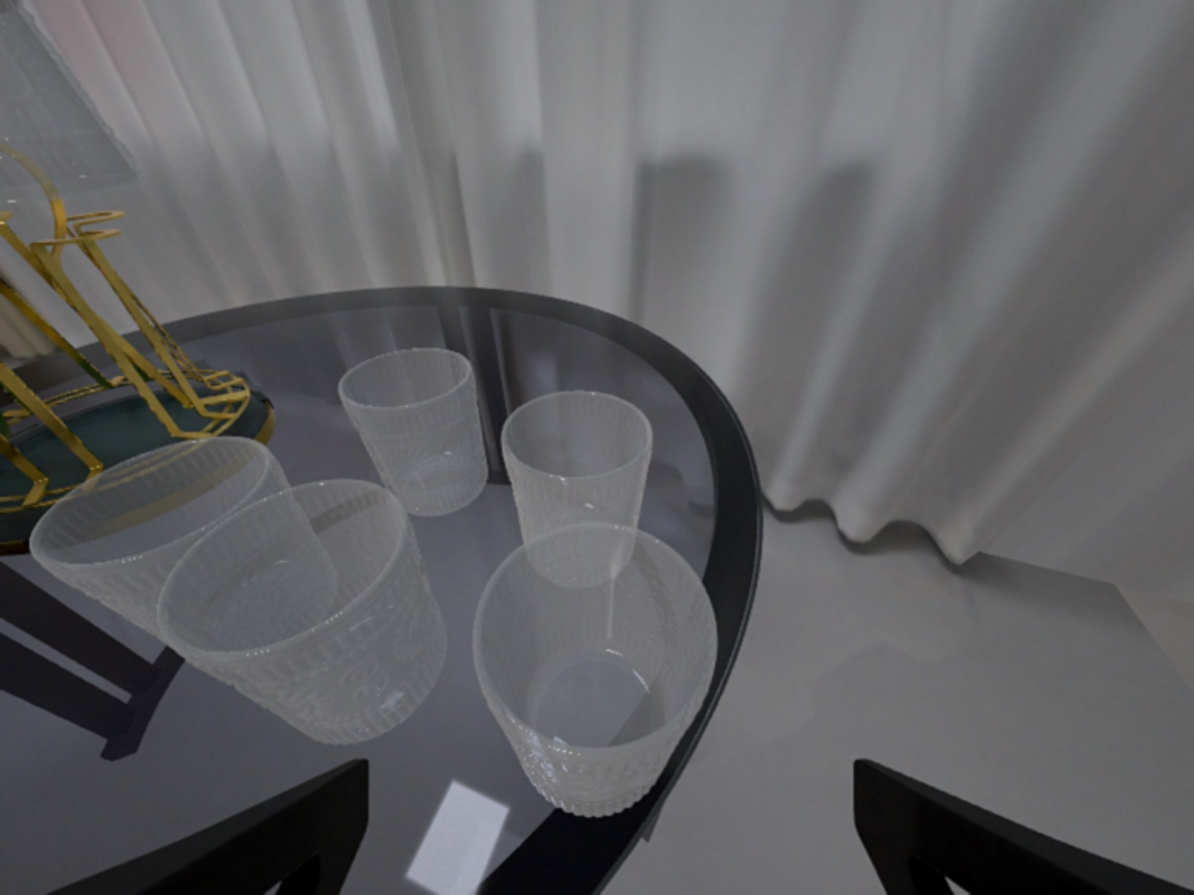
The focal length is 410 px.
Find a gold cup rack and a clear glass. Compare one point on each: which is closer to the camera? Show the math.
Gold cup rack: at (39, 409), depth ≈ 24.6 cm
Clear glass: at (628, 630), depth ≈ 19.7 cm
Compare the depths: 19.7 < 24.6
Answer: clear glass
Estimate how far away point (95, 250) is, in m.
0.253
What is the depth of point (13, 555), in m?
0.260
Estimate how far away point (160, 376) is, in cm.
31.9
